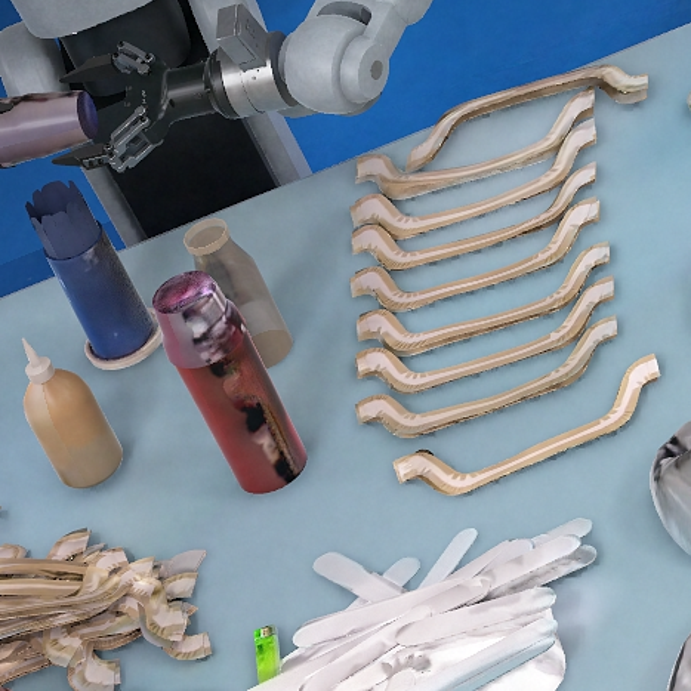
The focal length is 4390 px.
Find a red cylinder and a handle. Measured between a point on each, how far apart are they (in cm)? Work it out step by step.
Red cylinder: pixel (238, 422), depth ≈ 422.5 cm
Handle: pixel (385, 415), depth ≈ 429.6 cm
Offset in the image plane ≈ 13.8 cm
Depth offset = 429.6 - 422.5 = 7.1 cm
Total distance = √(offset in the image plane² + depth offset²) = √(13.8² + 7.1²) = 15.5 cm
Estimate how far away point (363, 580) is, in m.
4.119
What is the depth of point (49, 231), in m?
4.432
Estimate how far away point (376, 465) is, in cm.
425.9
